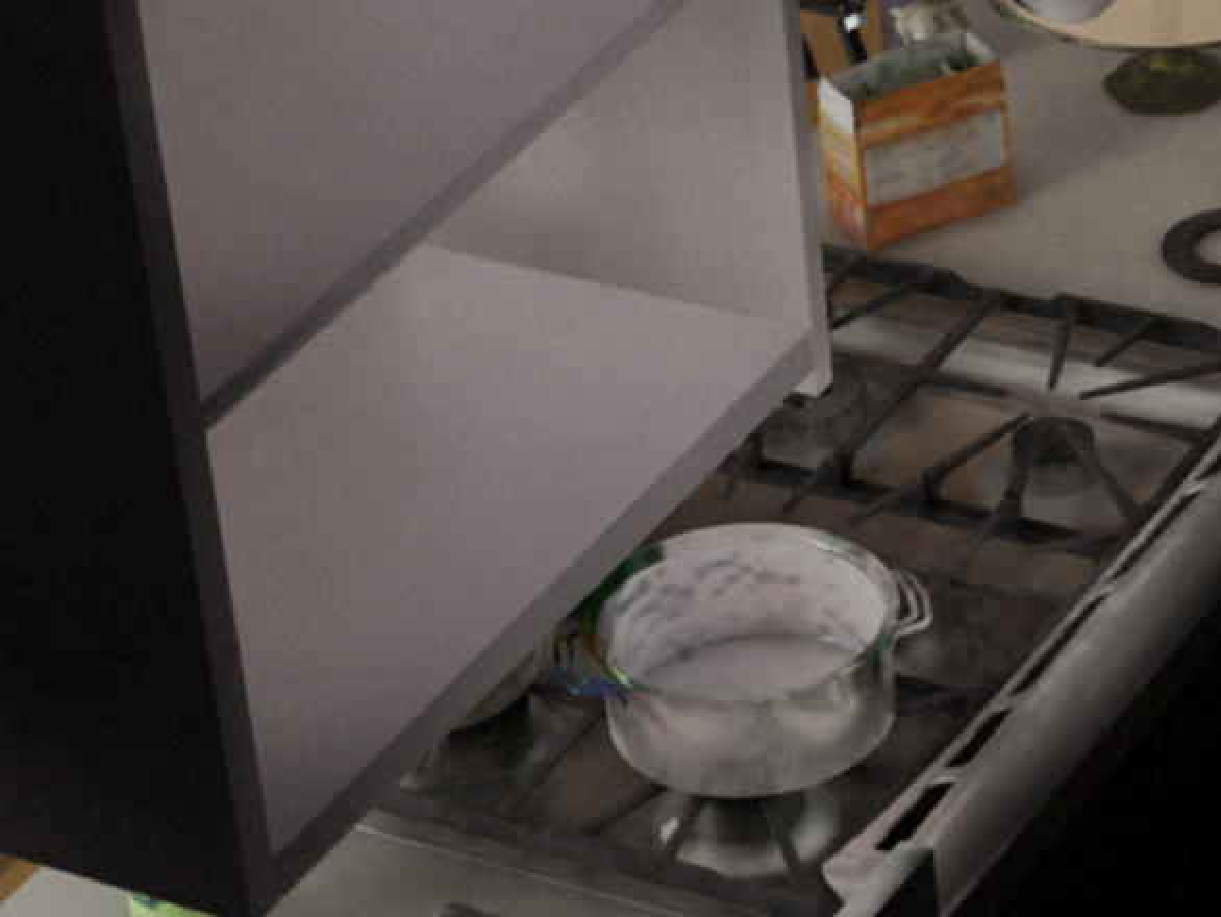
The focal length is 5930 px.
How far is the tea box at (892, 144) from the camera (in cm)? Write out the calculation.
Real span ≈ 15.6 cm
Endpoints: (825, 166), (1008, 108)
Span in the image = sqrt((1008 - 825)^2 + (166 - 108)^2) = 192 px
Distance = focal length * real span / span in the image = 5930 * 15.6 / 192 = 481.8 cm
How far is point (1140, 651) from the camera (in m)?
4.258
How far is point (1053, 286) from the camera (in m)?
4.748
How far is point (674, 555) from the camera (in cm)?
422.8
